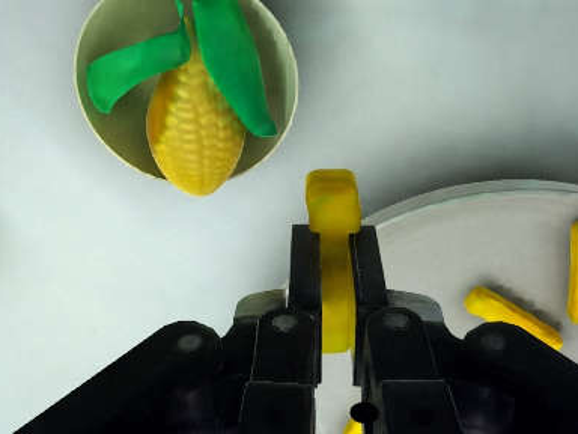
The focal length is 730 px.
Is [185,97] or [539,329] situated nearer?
[185,97]

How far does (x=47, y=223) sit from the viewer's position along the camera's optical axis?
0.343 metres

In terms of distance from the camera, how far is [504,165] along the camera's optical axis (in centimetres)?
32.3

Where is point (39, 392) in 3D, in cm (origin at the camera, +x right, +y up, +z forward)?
(-13.2, -9.3, 39.4)

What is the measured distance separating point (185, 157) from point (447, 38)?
0.119 m

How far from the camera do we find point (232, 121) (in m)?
0.264

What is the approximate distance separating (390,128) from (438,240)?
5.9cm

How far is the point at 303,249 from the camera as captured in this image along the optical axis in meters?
0.172

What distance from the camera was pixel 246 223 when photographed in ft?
1.117

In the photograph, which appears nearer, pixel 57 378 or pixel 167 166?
pixel 167 166

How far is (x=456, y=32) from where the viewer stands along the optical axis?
0.295m

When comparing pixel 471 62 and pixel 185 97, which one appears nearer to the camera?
pixel 185 97

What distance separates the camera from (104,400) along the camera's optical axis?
0.127 metres

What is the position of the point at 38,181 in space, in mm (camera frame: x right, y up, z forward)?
(-112, 16, 333)

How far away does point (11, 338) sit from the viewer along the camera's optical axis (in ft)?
1.234

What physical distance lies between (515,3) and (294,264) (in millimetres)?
178

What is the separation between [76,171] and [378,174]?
135mm
